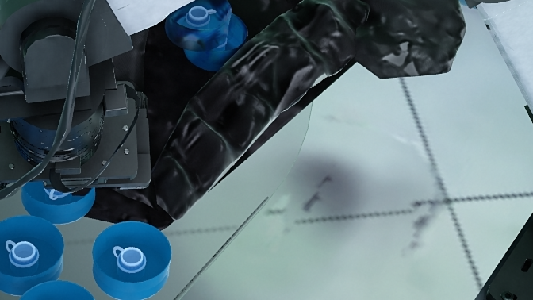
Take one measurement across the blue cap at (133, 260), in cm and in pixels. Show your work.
Real size ≈ 5.9 cm
Opposite edges: (92, 260), (170, 260)
Size in pixels = 170 - 92 = 78 px
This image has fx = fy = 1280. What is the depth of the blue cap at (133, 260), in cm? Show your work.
Depth = focal length × real size / size in pixels = 1280 × 5.9 / 78 = 96.8 cm
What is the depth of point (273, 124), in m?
1.068
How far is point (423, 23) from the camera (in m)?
1.067
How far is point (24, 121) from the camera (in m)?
0.730
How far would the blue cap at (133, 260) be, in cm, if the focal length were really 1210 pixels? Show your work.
Depth = focal length × real size / size in pixels = 1210 × 5.9 / 78 = 91.5 cm
